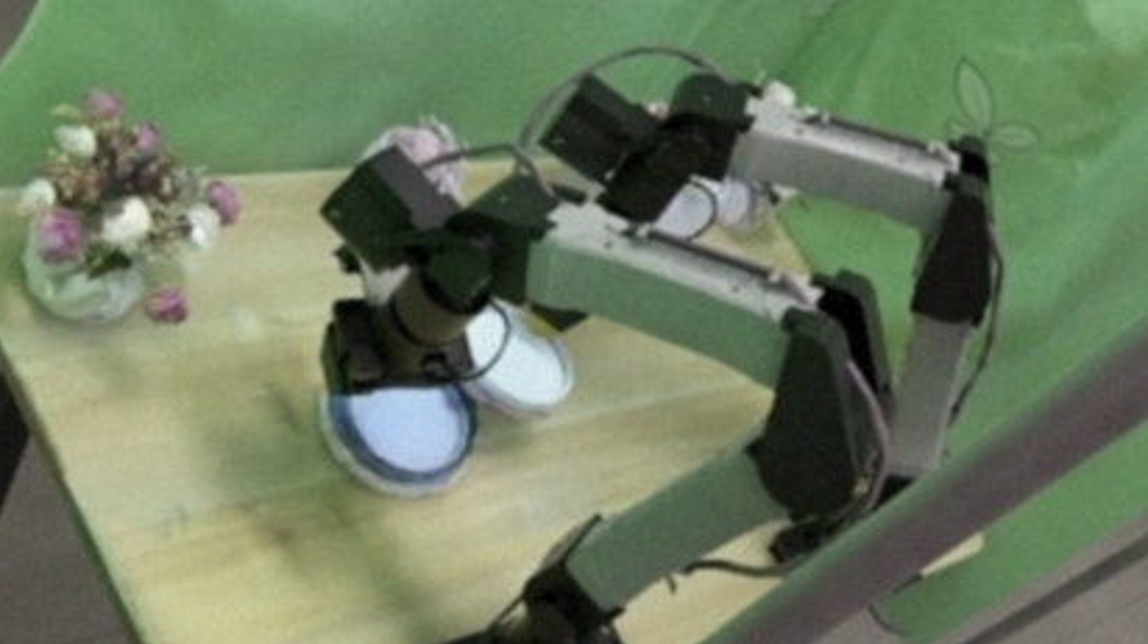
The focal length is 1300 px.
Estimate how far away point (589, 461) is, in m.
1.285
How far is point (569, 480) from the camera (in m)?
1.257
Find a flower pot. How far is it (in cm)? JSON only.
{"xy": [73, 269], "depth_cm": 101.0}
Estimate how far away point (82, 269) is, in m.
1.009
